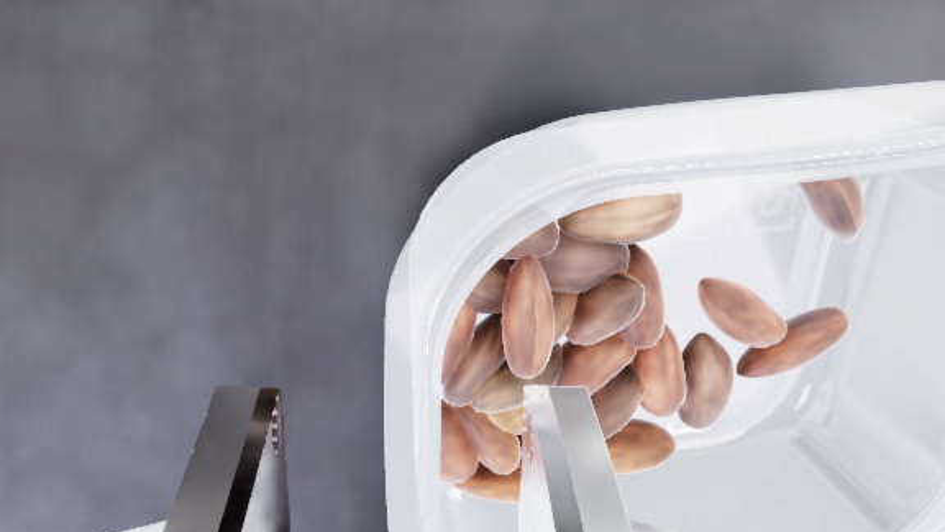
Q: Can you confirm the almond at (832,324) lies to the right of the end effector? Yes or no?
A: yes
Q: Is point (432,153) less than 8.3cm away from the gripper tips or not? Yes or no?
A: yes
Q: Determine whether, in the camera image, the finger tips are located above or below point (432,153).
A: In the camera image, the finger tips are below point (432,153).
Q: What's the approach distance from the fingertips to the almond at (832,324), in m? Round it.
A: I'd say 0.04m.
